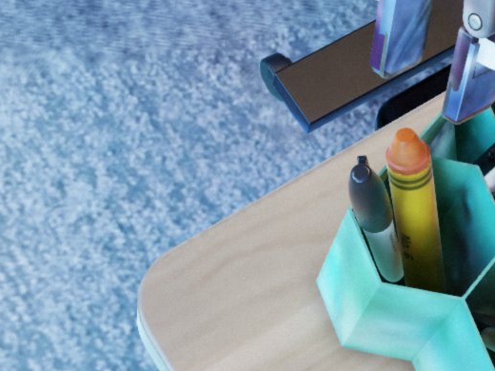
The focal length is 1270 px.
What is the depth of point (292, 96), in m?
1.30
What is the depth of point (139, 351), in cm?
127.1
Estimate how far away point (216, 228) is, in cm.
54.0
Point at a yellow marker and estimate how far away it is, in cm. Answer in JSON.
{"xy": [405, 158], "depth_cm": 44.2}
